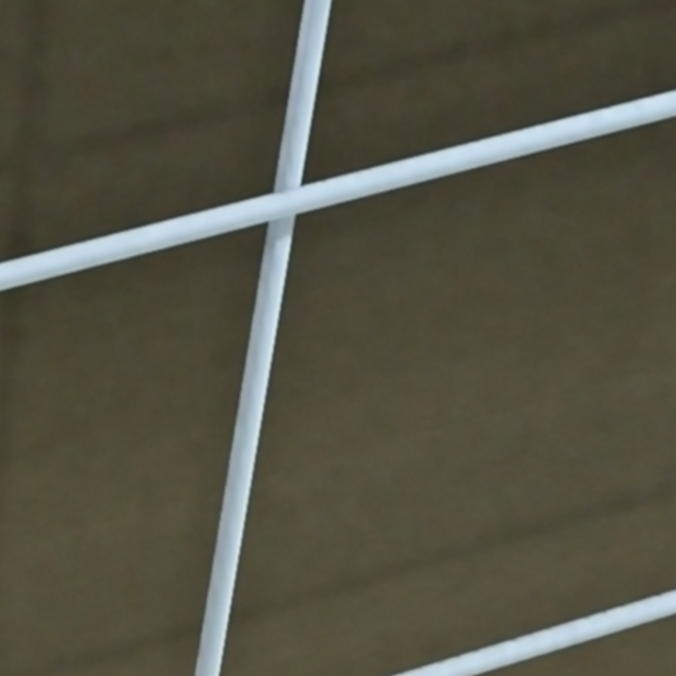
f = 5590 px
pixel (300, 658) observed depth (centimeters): 57.7
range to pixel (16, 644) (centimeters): 55.3
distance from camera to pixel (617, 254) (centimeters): 56.4
